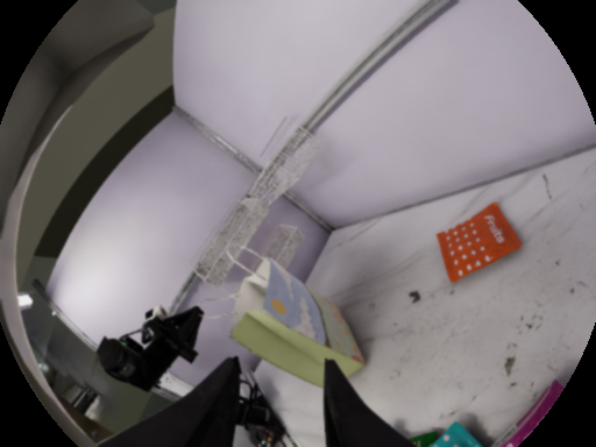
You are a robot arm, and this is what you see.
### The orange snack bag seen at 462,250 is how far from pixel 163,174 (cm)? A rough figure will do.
Around 97 cm, point to point.

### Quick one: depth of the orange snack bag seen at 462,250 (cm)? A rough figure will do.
That's 32 cm.

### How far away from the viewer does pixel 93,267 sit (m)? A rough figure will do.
That's 0.55 m.

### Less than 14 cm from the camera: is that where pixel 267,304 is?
No

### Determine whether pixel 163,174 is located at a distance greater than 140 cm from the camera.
No

